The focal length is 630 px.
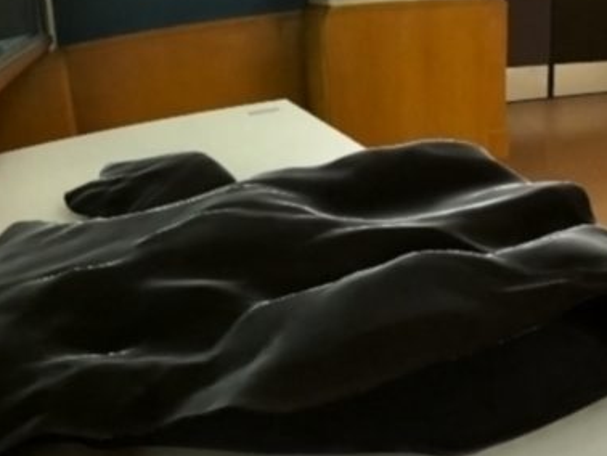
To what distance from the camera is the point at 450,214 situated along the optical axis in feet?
1.290

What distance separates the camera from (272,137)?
2.786 feet

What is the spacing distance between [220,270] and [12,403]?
150 millimetres

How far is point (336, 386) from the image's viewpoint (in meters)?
0.241

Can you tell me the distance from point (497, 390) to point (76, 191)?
0.518 metres

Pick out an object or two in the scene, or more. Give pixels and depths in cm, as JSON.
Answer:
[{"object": "black cloth garment", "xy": [307, 310], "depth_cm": 30.2}]

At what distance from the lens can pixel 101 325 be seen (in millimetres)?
366

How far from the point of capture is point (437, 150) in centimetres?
54.6

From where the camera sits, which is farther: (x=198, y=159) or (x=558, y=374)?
(x=198, y=159)

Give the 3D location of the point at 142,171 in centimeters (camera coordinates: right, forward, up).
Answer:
(-17.0, 65.3, 6.0)

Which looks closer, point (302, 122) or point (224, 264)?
point (224, 264)

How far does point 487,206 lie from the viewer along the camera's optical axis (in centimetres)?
40.0

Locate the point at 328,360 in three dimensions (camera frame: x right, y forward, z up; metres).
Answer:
(0.009, 0.253, -0.053)

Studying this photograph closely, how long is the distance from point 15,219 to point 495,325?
57.3 centimetres

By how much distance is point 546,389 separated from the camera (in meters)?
0.297

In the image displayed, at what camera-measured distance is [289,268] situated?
1.227 ft

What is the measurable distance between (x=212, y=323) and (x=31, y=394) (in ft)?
0.349
